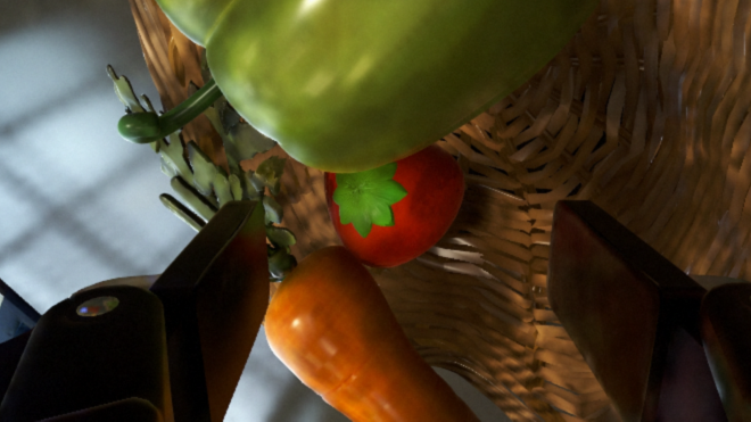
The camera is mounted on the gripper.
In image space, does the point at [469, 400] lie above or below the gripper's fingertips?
Below.

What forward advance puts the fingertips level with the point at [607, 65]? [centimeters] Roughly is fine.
5 centimeters.

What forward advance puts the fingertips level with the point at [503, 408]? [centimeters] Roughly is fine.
3 centimeters.

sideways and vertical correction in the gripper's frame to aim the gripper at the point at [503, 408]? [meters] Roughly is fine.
0.03 meters right, 0.07 meters down.

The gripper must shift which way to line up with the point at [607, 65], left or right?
Right.

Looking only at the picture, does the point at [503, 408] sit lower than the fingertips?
Yes.

